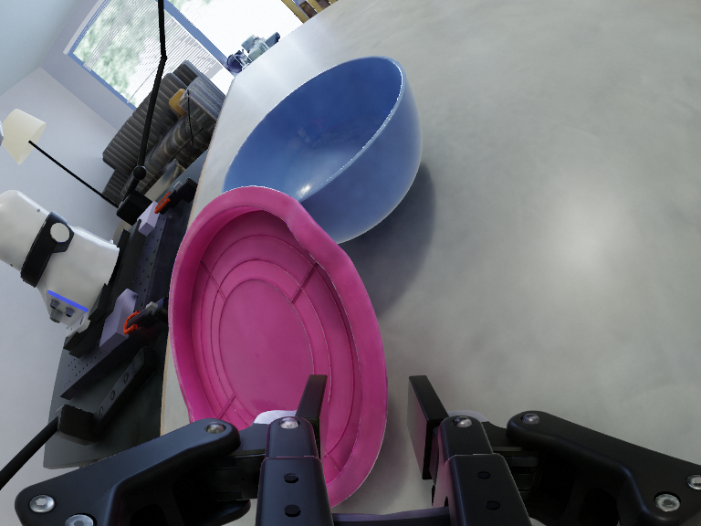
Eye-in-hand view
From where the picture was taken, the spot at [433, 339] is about 0.169 metres away.
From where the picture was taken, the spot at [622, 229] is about 0.134 metres away.
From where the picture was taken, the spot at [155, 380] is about 0.348 metres away.
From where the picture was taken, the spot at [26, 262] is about 0.346 metres away.
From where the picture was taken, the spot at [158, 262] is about 0.456 metres away.
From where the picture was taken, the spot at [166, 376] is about 0.294 metres away.
